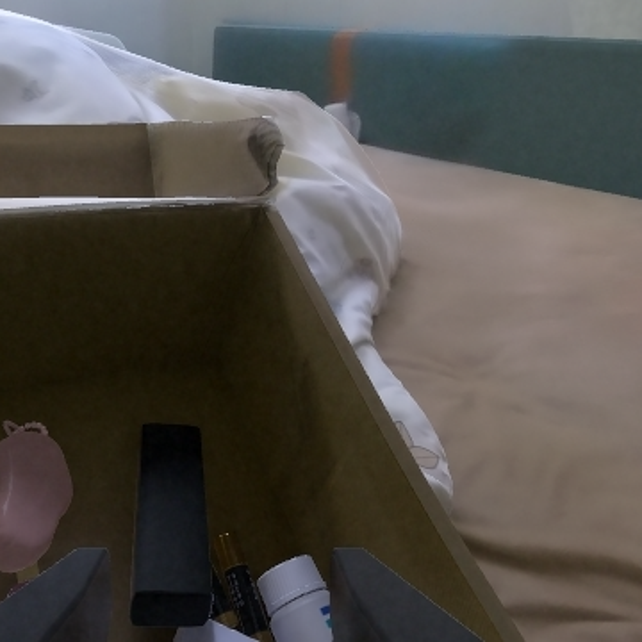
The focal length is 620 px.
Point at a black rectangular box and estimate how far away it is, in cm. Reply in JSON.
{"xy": [166, 512], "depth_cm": 22.9}
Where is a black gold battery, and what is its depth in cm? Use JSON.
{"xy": [243, 594], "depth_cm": 23.9}
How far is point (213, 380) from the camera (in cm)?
31.3
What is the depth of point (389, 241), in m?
0.596
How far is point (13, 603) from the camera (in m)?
0.066
